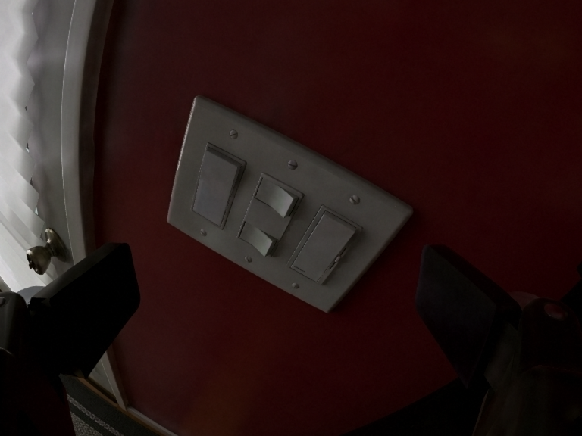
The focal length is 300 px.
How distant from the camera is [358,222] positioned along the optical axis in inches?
7.89

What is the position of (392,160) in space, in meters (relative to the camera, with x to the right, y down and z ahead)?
(0.064, -0.036, 0.179)

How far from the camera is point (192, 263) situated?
0.943 feet

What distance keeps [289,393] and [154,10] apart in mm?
457

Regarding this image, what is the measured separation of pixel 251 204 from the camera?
218 mm

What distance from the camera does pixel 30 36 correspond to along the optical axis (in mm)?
207

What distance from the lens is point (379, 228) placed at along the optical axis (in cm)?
19.7

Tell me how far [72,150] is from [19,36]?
0.626ft

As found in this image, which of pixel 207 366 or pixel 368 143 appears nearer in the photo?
pixel 368 143

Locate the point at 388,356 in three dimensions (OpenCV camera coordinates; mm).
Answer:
(99, 141, 271)

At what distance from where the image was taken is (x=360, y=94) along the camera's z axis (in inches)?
6.52

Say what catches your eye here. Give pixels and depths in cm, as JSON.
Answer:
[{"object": "light switch plate", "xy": [263, 154], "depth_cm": 19.7}]

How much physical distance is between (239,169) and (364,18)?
12.9cm

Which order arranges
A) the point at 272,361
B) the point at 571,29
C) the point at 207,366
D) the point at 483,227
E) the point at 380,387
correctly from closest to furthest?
the point at 571,29 → the point at 483,227 → the point at 380,387 → the point at 272,361 → the point at 207,366

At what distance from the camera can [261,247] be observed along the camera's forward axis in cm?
23.4

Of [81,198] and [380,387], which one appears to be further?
[380,387]

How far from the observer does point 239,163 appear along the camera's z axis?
20.5cm

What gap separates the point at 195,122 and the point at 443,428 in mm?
310
